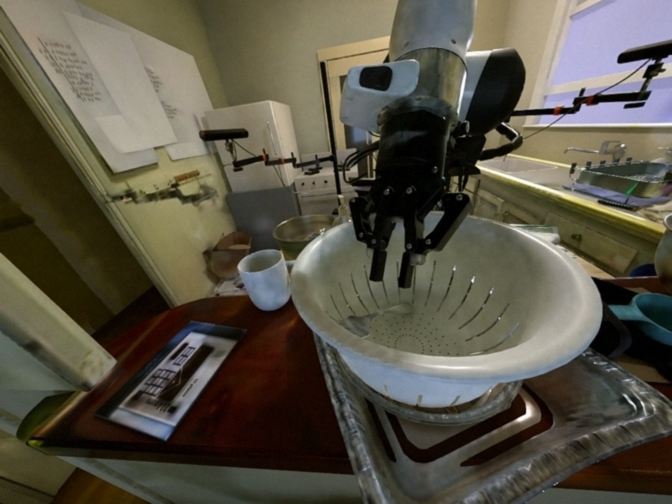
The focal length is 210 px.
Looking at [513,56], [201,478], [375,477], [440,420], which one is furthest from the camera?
[201,478]

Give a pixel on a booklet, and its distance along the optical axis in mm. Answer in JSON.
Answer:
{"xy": [180, 366], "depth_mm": 333}

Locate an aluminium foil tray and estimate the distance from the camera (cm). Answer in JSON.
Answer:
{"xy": [611, 404], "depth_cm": 19.3}

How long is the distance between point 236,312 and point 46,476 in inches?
64.58

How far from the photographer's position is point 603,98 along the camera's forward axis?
2.307ft

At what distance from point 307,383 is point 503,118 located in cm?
44.6

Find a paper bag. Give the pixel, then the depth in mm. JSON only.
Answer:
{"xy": [245, 248], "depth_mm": 2013}

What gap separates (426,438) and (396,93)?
0.349 m

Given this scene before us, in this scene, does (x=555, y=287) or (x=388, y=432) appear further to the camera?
(x=388, y=432)

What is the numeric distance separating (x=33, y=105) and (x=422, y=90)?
6.457ft

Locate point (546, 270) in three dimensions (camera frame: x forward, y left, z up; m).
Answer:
(0.193, -0.190, -0.017)

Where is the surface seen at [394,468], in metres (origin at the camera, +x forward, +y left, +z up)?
(0.209, -0.057, -0.212)

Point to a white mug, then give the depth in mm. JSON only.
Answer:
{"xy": [254, 273], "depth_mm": 360}

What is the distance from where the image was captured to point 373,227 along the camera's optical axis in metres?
0.332

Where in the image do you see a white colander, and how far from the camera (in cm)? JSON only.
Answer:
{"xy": [509, 258], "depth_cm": 24.0}

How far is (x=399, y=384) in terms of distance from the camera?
173 mm

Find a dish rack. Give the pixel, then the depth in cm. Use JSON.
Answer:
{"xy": [624, 185], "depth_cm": 94.0}

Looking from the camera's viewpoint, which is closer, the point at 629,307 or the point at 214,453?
the point at 214,453

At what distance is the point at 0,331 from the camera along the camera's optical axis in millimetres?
250

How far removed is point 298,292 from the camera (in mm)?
197

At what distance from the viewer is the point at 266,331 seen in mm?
377

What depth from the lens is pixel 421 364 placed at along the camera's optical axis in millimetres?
124

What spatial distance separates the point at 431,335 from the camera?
308 millimetres
